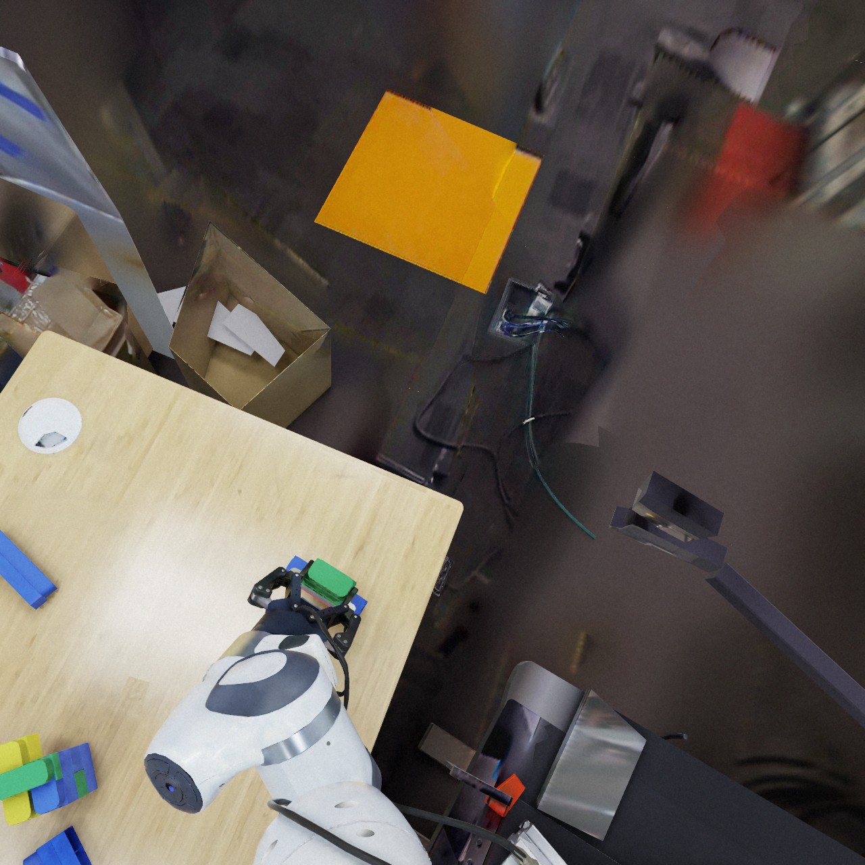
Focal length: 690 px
Query: How long is the silver-grey panel at (x=595, y=743) physically (centimeters)? Return JSON.
Result: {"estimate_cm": 16.3}
Query: Estimate, in the real 3D scene, the distance from the blue block at (x=34, y=583) to the silver-grey panel at (x=595, y=743). Use centimeters. Return JSON.
Result: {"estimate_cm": 84.0}
Query: Confirm or deny: the silver-grey panel at (x=595, y=743) is wider than 20 cm. Return JSON.
Result: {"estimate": false}
Query: What distance is the grommet cap from the camera at (centimeters)? Return JSON.
Result: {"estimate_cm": 109.3}
